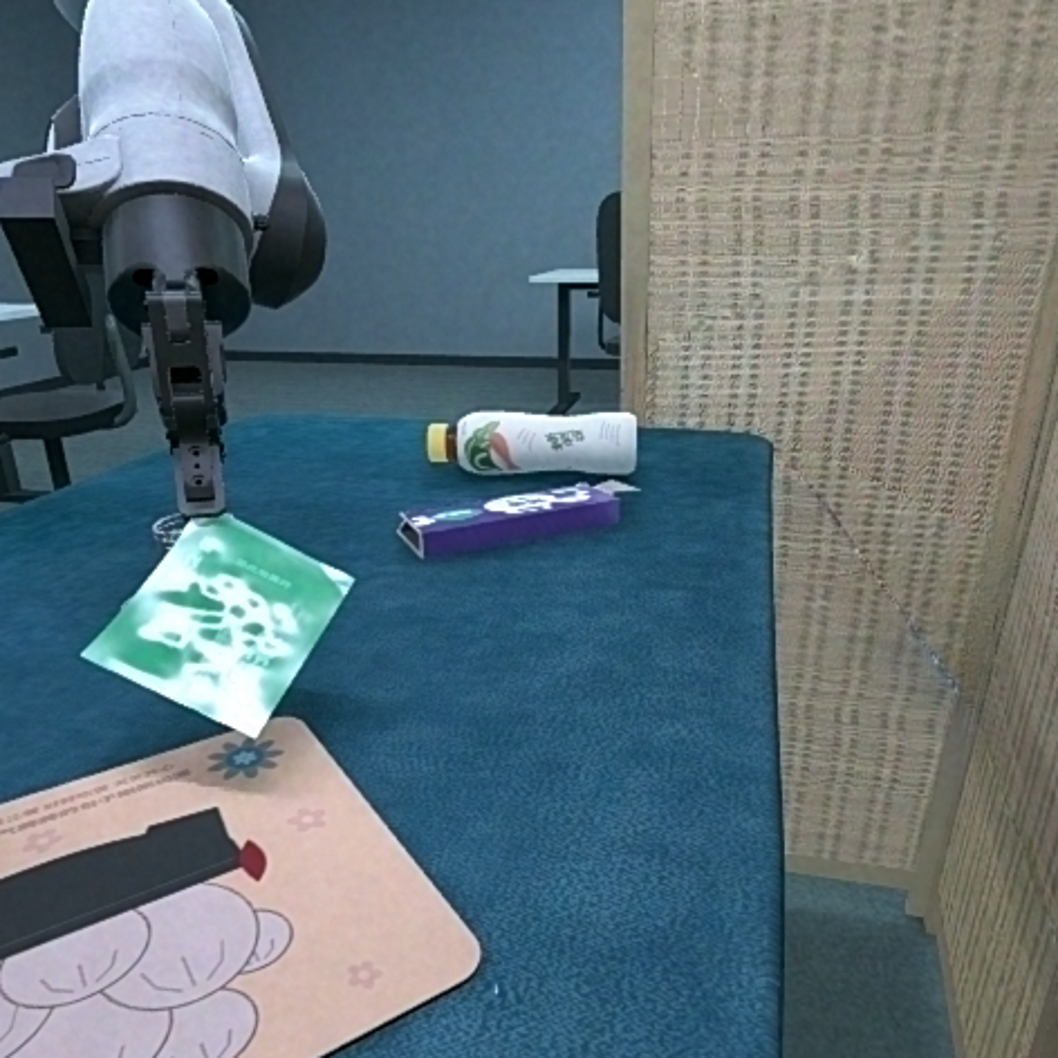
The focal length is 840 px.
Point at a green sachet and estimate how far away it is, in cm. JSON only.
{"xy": [214, 613], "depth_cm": 40.2}
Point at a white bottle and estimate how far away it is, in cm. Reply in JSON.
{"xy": [597, 453], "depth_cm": 84.7}
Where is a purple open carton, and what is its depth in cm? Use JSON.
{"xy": [458, 530], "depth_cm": 67.2}
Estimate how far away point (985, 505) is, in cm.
103.8
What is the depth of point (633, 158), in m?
1.001
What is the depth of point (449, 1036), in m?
0.275
